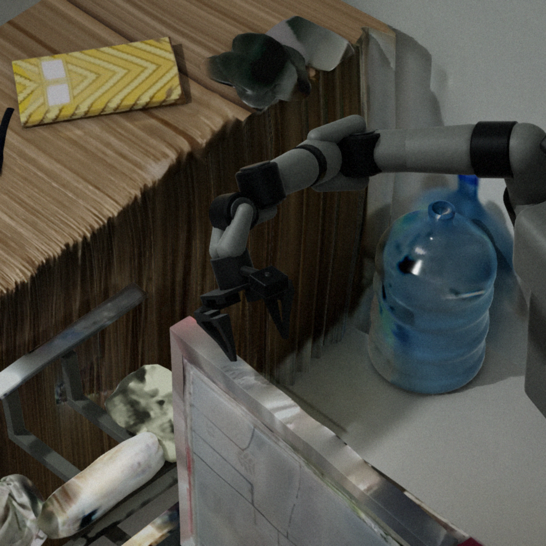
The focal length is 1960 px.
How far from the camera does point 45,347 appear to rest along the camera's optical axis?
134.81 inches

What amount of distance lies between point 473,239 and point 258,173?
160.0 centimetres

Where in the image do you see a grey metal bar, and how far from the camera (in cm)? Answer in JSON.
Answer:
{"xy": [38, 363], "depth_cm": 340.0}

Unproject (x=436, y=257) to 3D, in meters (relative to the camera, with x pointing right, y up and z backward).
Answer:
(0.359, 0.034, -4.296)

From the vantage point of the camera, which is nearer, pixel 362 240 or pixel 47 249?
pixel 47 249

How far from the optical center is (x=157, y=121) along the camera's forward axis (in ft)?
12.964

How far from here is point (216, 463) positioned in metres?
2.976

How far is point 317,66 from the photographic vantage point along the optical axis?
4.041 metres

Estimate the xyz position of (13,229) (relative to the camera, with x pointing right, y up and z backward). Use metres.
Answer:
(-0.496, 0.083, -3.755)

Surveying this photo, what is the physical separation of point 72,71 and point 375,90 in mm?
675

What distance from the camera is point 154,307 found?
4.069 meters

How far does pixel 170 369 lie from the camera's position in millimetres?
4199

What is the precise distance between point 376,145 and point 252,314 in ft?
4.447

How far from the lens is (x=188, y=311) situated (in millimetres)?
4163

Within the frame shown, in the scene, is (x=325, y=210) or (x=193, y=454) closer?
(x=193, y=454)

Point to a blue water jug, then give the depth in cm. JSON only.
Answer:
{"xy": [431, 345], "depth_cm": 440.3}

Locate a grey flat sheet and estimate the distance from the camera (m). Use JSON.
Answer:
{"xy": [311, 39], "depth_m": 4.105}

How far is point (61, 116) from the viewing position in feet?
12.975

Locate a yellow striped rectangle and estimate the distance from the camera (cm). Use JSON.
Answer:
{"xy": [137, 72], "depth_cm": 402.2}

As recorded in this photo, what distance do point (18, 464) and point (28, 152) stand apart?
62.5 centimetres
